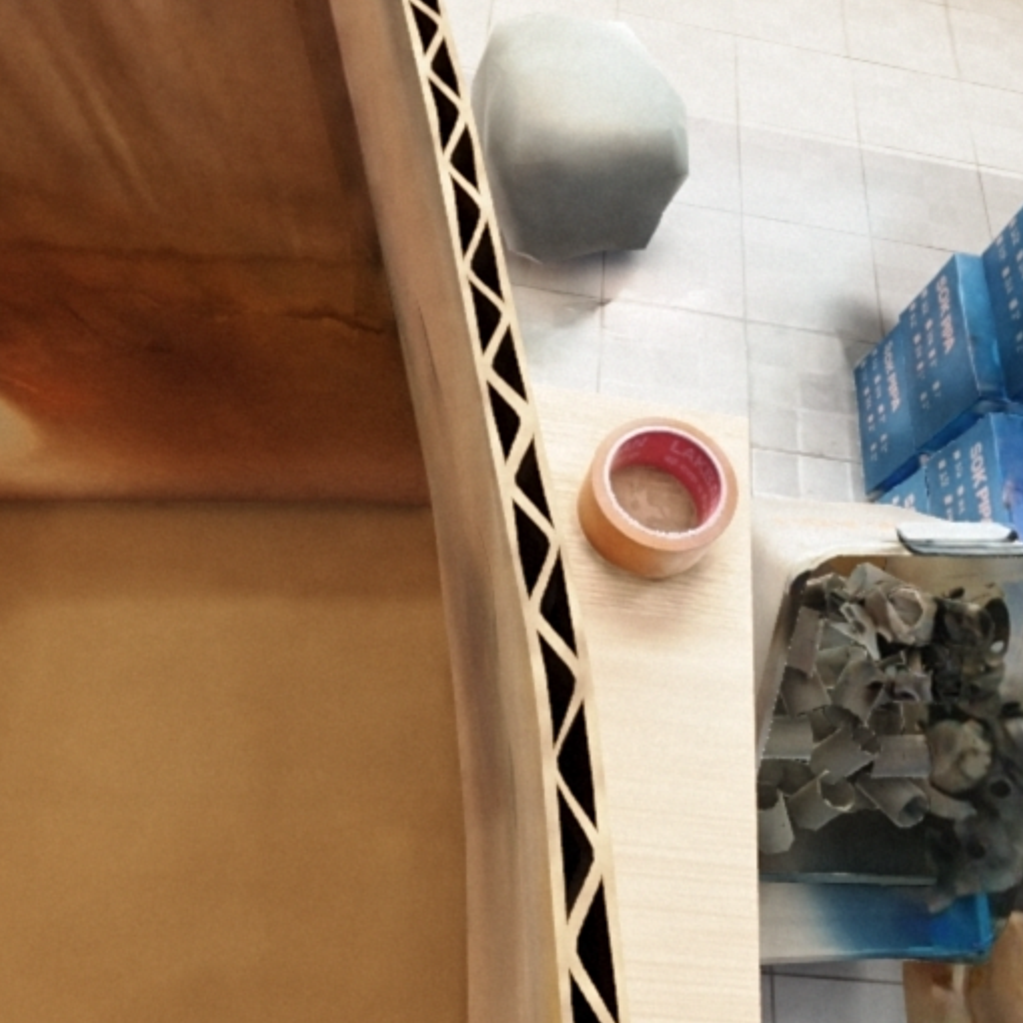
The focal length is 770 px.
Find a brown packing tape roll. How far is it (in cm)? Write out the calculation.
Location: (667, 559)
Edge pixels: (621, 570), (693, 426)
Apparent size = sqrt((693 - 621)**2 + (570 - 426)**2) = 161 px
Physical size ~ 10.6 cm
Depth = focal length * physical size / apparent size = 770 * 10.6 / 161 = 50.7 cm
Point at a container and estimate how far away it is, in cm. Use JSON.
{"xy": [959, 707], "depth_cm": 98.0}
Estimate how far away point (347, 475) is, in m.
0.372
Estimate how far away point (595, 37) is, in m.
1.408
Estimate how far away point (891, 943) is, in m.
0.871
